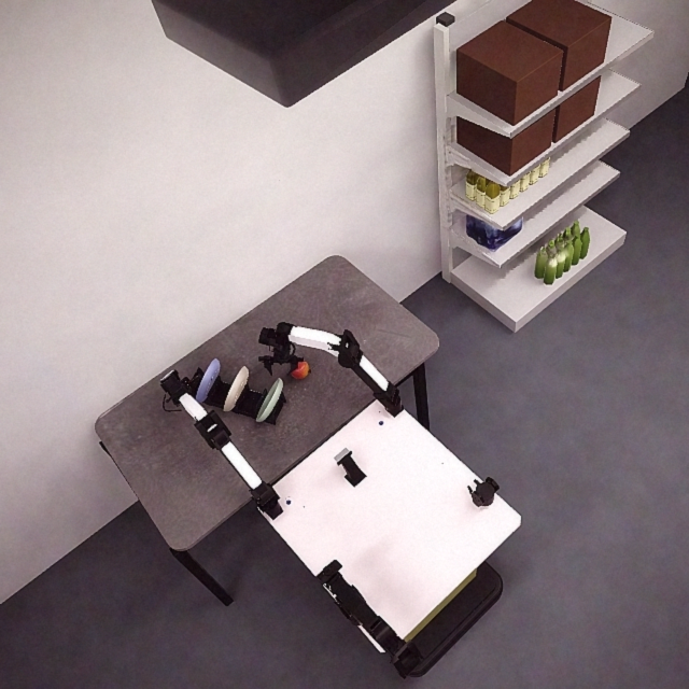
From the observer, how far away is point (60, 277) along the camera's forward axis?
97.29 inches

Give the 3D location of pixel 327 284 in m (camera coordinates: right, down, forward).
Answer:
(-0.075, -0.270, 3.235)

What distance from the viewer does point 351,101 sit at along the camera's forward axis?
2854 mm

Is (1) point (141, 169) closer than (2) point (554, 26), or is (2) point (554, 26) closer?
(1) point (141, 169)

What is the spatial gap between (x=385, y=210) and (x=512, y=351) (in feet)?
3.374

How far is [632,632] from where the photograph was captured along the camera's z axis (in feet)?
9.683

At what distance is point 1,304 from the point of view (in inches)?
93.88

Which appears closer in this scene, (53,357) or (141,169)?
(141,169)

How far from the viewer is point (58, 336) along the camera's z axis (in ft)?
8.610

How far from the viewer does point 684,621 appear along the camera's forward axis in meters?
2.948

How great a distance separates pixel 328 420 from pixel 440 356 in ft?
3.813

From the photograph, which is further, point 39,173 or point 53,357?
point 53,357

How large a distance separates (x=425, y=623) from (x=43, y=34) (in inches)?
98.51

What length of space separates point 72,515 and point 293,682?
1261 millimetres

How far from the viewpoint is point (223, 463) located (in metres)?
2.800

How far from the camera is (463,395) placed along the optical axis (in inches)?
144.68

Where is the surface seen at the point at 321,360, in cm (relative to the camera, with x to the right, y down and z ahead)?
(-9.7, 6.6, 301.0)
